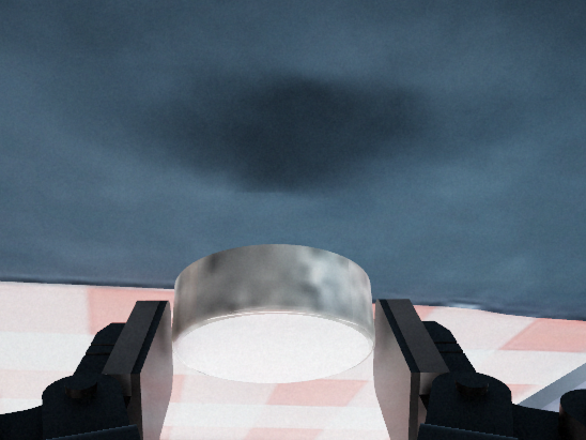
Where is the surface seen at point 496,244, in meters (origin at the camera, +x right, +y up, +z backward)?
(0.061, -0.007, -0.215)

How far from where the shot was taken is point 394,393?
136mm

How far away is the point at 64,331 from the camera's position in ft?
0.839

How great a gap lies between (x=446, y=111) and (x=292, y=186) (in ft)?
0.145

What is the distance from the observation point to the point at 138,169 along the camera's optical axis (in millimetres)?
172

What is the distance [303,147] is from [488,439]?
3.61 inches

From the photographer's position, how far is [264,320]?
0.445ft

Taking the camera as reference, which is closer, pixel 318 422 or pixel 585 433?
pixel 585 433

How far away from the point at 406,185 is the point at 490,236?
0.040m

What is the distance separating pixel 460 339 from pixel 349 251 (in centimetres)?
9.0

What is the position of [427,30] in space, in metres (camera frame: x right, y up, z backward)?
(0.026, 0.037, -0.137)

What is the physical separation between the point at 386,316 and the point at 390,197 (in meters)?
0.052

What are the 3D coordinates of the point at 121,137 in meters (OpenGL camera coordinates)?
(-0.039, 0.019, -0.161)

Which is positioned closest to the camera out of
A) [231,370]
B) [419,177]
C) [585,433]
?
[585,433]

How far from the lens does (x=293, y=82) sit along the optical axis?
14.8cm

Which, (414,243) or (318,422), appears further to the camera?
(318,422)

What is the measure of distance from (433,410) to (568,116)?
87 mm

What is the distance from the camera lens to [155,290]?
0.755 ft

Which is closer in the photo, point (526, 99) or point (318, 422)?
point (526, 99)

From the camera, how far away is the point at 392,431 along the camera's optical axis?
13.8 centimetres

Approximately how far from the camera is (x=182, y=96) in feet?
0.492

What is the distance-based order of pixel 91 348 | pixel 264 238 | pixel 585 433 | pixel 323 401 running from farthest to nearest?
pixel 323 401 > pixel 264 238 > pixel 91 348 > pixel 585 433

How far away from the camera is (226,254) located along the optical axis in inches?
5.51
